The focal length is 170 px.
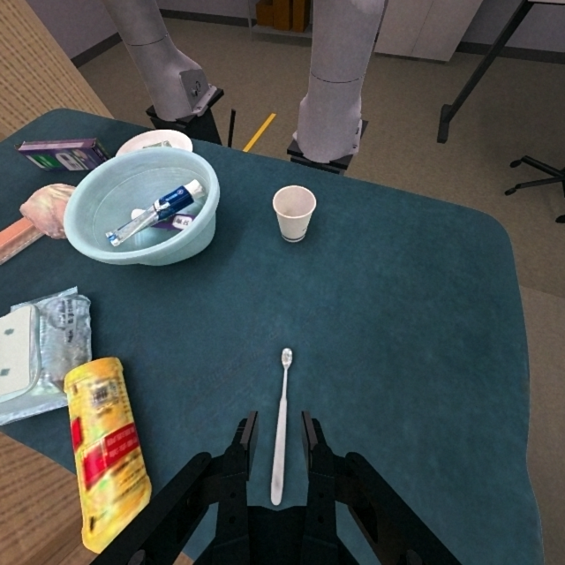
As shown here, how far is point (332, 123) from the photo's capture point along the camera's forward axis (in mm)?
381

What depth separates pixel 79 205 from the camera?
304 millimetres

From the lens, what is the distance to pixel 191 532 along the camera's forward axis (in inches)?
3.35

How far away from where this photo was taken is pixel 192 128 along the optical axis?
1.824 ft

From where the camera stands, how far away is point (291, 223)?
30.6 cm

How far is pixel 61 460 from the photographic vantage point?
248mm

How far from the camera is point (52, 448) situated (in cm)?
25.3

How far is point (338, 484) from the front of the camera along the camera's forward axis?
9.6 cm

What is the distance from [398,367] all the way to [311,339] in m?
0.146

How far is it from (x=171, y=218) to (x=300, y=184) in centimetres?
30.8

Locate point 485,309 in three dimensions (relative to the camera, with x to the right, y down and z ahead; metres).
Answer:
(0.365, 0.048, 0.309)

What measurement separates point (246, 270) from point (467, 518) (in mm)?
463

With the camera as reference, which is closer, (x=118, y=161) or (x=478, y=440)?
(x=478, y=440)

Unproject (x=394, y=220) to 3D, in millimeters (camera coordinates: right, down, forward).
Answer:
(250, -139, 384)

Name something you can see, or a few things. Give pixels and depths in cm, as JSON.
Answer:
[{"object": "white paper cup", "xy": [296, 219], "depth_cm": 29.4}, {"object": "white brush", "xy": [280, 457], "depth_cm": 23.6}, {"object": "purple toothpaste box", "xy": [82, 150], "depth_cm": 42.7}, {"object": "yellow bottle", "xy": [92, 386], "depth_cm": 23.4}]

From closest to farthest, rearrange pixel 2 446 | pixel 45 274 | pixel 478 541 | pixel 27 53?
pixel 478 541
pixel 45 274
pixel 2 446
pixel 27 53

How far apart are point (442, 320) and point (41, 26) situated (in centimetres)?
186.1

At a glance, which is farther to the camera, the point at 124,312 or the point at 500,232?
the point at 500,232
